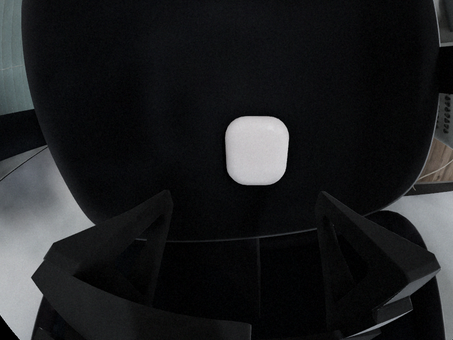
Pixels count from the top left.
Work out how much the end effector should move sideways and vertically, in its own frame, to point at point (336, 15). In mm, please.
right 72 mm; up 116 mm
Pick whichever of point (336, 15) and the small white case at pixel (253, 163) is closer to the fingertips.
the small white case
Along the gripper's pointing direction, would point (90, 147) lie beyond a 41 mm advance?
yes
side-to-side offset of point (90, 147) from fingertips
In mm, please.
left 178 mm
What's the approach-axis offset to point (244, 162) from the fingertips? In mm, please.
50 mm
